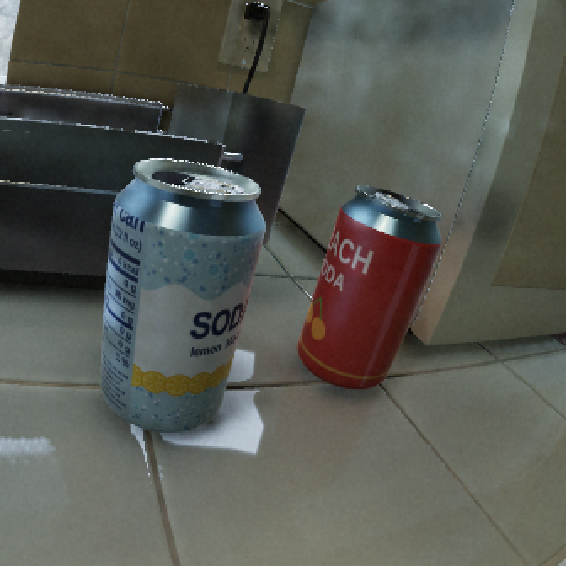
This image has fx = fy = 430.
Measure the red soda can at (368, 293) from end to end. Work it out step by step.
Physical size ≈ 12.9 cm
Edge pixels: (337, 387), (401, 195)
Apparent size = √((401 − 337)² + (387 − 195)²) = 202 px
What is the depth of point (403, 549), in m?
0.153
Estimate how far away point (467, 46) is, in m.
0.277
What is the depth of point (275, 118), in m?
0.271
